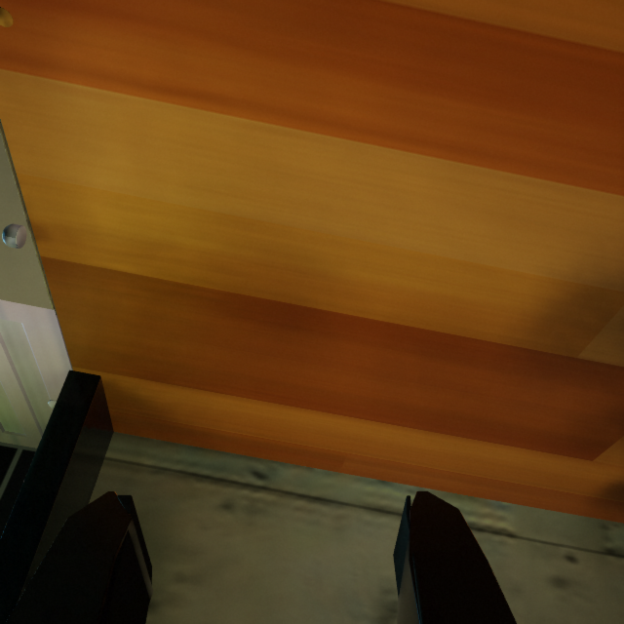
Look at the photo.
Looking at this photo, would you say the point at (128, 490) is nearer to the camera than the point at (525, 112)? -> No
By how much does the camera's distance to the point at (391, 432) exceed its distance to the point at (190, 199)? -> 8.1 centimetres
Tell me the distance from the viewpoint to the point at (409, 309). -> 17.5 centimetres
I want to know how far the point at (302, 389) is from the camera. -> 21.6 centimetres
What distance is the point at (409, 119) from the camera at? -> 12.7 centimetres
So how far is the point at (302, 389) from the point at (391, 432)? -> 4.2 centimetres
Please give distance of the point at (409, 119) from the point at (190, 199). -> 5.8 centimetres
